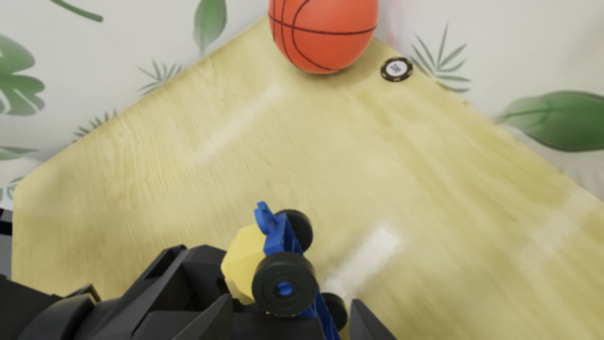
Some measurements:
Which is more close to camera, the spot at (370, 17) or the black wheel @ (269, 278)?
the black wheel @ (269, 278)

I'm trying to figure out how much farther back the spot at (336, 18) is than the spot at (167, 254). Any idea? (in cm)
approximately 8.6 cm

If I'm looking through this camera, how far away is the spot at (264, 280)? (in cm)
approximately 10.7 cm

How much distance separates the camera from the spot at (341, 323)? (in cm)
approximately 17.0 cm

